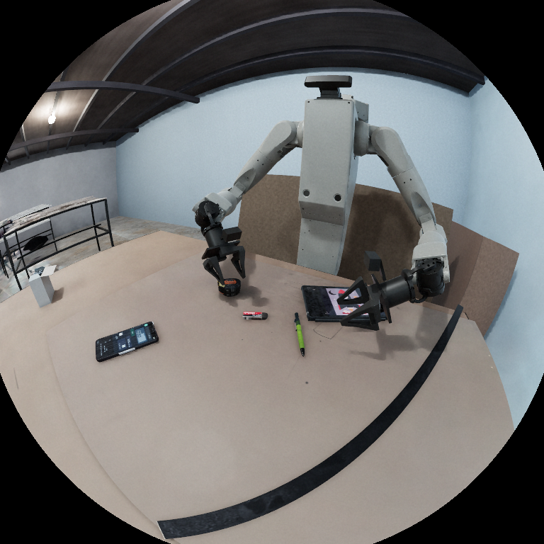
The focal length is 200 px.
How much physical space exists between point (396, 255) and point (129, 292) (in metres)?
1.458

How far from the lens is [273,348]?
0.420 m

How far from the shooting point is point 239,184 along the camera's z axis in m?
0.914

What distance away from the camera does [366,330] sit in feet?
1.565

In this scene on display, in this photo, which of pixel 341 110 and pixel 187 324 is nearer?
pixel 187 324

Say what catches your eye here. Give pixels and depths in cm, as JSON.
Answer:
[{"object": "black smartphone", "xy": [127, 344], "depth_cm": 36.0}, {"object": "small cardboard box", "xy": [45, 283], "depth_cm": 41.3}, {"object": "long black ruler", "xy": [374, 431], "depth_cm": 23.3}]

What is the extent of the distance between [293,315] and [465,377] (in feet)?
1.709

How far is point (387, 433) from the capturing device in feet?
0.739

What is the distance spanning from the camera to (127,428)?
200mm

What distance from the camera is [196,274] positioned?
70.4 cm

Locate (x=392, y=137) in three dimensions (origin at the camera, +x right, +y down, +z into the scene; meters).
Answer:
(0.447, -0.500, 0.526)

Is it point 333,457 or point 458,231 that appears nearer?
point 333,457

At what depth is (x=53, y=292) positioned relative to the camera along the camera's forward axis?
0.476 m

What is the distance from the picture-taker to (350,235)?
4.225ft

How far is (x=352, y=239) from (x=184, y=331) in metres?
1.200

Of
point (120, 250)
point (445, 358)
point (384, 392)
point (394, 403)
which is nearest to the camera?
point (394, 403)

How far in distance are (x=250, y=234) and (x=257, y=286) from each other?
1.087m

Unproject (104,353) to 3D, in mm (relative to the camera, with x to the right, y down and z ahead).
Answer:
(-385, 187, 319)
